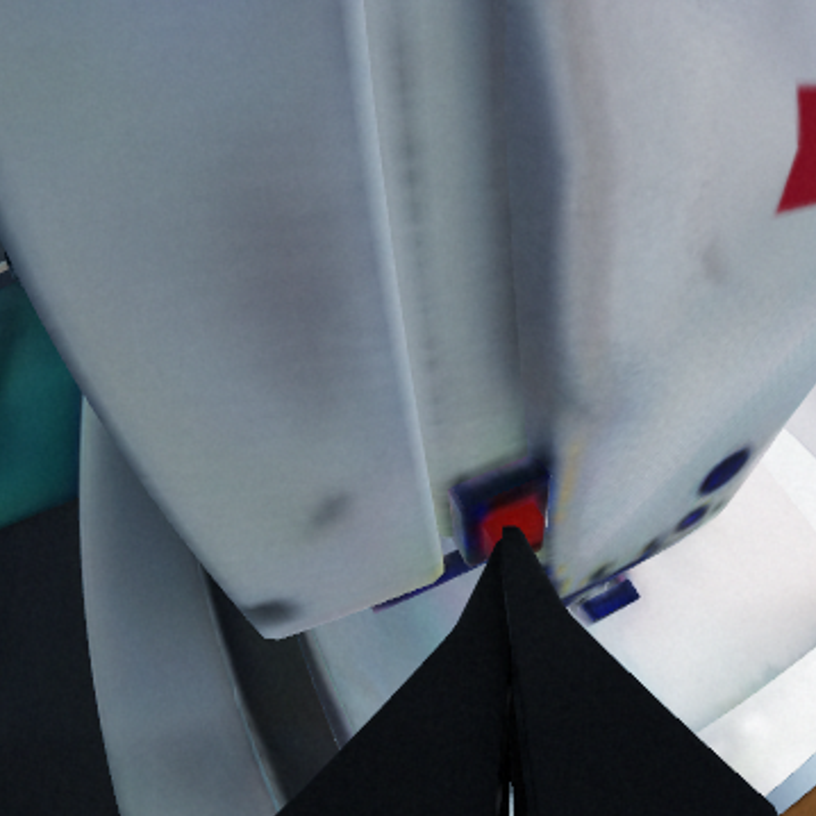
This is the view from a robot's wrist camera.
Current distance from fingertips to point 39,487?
It measures 38.6 cm.
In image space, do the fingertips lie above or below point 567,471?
In the 2D image, the fingertips are below point 567,471.
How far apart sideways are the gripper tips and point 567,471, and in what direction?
Roughly 1.1 cm to the right.
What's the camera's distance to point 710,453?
Around 15.1 cm.
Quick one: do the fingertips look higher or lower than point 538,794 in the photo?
In the photo, the fingertips appear higher than point 538,794.
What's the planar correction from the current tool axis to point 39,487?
You'd move 31.8 cm to the left and 13.5 cm down.
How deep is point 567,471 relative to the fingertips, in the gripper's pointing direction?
Roughly 1.2 cm.
